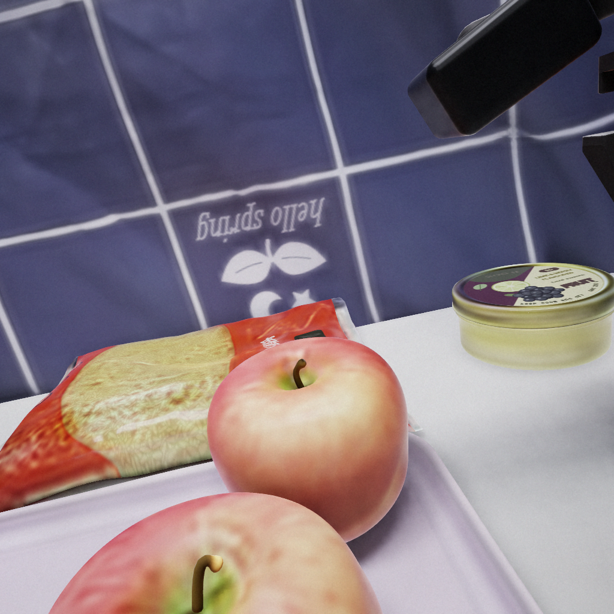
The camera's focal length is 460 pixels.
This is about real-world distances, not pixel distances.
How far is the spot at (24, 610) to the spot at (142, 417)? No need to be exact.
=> Around 4 in
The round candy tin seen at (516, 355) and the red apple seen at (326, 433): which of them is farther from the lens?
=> The round candy tin
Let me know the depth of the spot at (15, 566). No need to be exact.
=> Around 8 in
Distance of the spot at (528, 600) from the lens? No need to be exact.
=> Around 5 in
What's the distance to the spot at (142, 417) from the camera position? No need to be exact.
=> Around 9 in
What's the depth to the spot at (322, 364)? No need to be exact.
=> Around 7 in
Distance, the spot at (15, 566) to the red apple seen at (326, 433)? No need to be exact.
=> Around 6 in
